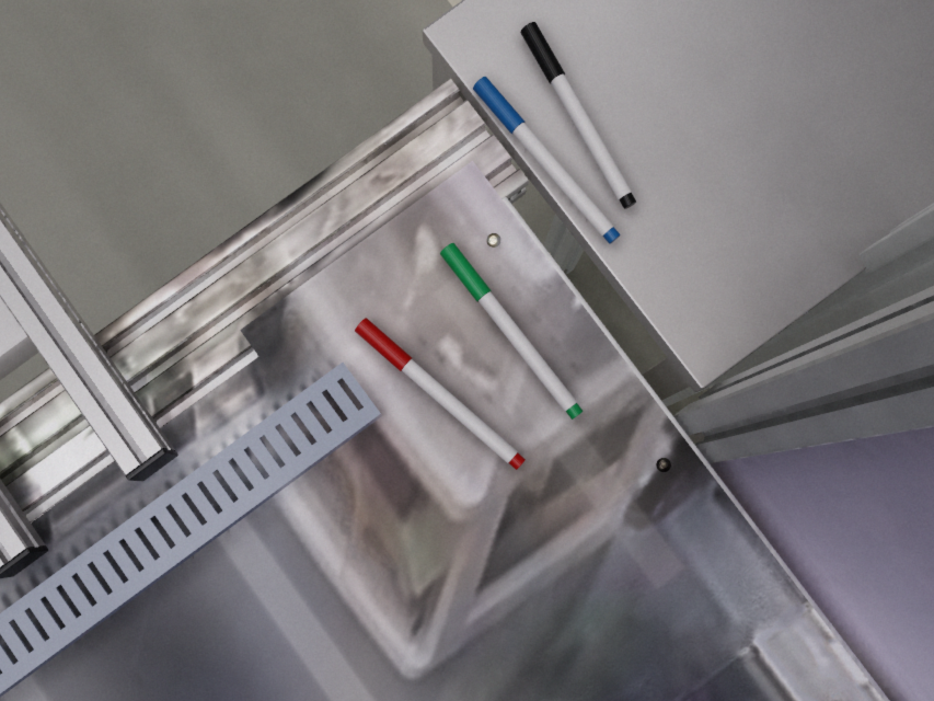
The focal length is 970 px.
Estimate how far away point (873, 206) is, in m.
0.640
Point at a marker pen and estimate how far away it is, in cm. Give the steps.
Pixel: (566, 186)
Endpoints: (477, 81), (615, 239)
Span in the image = sqrt((615 - 477)^2 + (239 - 81)^2) = 210 px
True span: about 14.0 cm
Distance from the camera = focal length * true span / span in the image = 970 * 14.0 / 210 = 64.7 cm
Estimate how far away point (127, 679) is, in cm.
63.5
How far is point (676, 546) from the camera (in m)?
0.626
